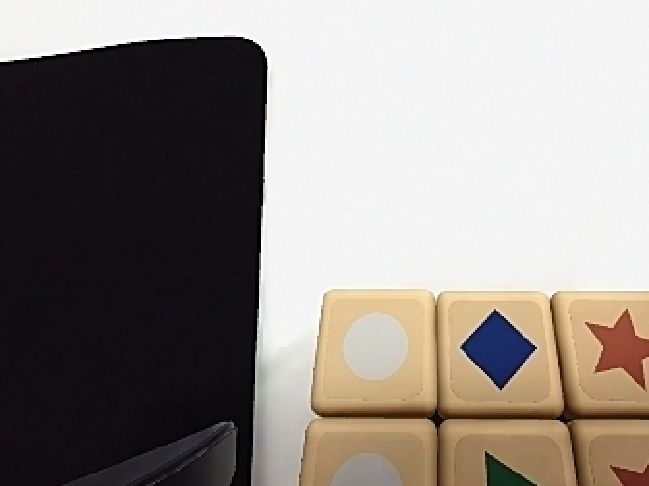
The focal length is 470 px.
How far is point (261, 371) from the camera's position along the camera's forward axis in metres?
0.14

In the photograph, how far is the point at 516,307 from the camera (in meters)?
0.07

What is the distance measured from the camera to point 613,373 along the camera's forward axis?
0.215ft

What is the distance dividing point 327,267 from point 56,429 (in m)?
0.07

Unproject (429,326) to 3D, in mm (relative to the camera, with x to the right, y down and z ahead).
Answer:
(18, 13, 75)

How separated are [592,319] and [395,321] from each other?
0.03 meters

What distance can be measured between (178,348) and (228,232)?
3.4cm

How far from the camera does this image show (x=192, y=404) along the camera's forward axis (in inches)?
5.24

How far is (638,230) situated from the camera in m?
0.13

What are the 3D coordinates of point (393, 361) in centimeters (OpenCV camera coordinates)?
(1.2, 1.7, 7.3)

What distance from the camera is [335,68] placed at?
178mm

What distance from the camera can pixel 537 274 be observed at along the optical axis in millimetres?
130

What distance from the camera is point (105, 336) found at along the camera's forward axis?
145 millimetres

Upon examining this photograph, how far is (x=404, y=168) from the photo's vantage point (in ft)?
0.50

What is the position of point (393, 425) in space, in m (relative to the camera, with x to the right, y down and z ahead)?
(0.012, 0.025, 0.071)
